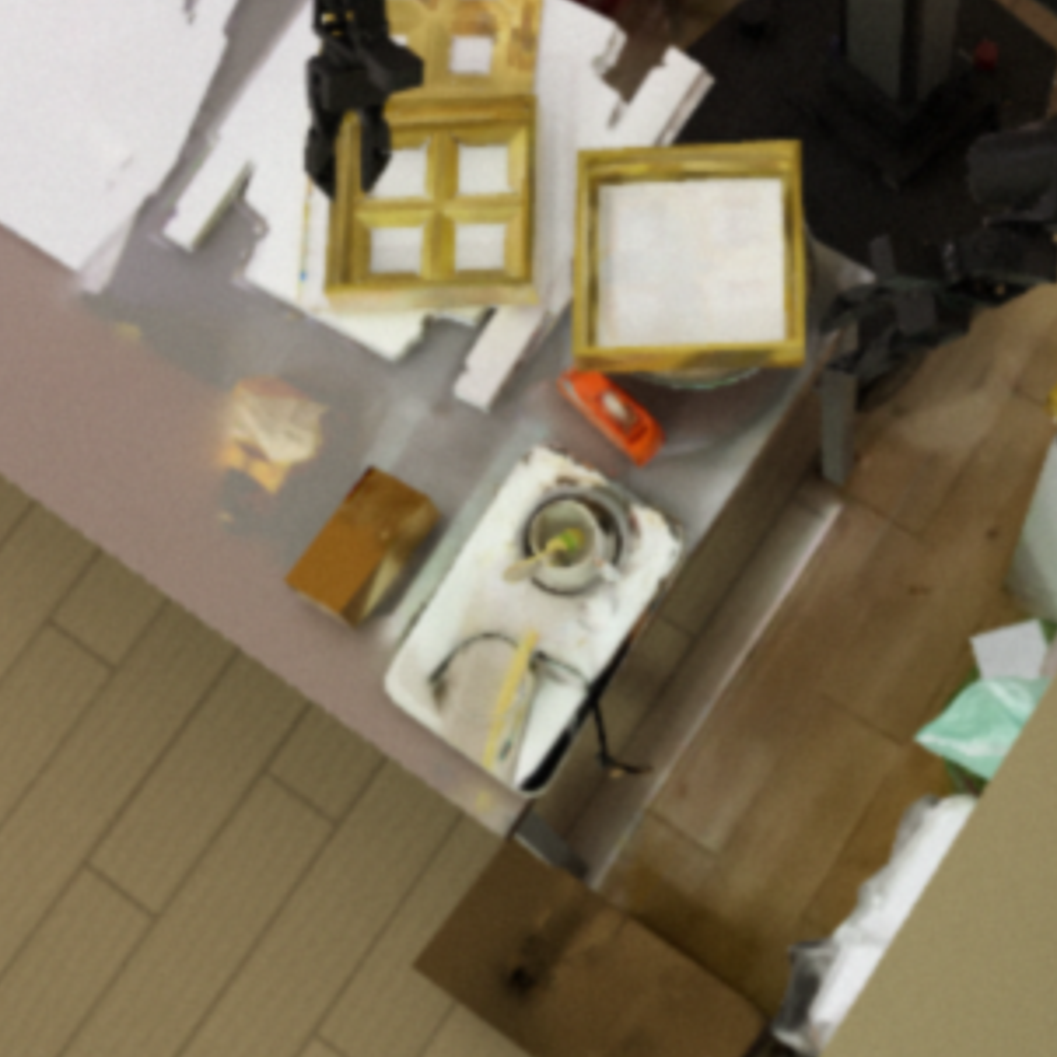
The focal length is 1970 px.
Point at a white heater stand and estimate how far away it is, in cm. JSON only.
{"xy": [456, 691], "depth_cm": 223.6}
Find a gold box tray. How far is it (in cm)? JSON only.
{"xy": [684, 288], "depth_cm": 229.6}
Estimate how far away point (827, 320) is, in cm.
209.1
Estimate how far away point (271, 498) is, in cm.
239.8
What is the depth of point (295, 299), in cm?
246.8
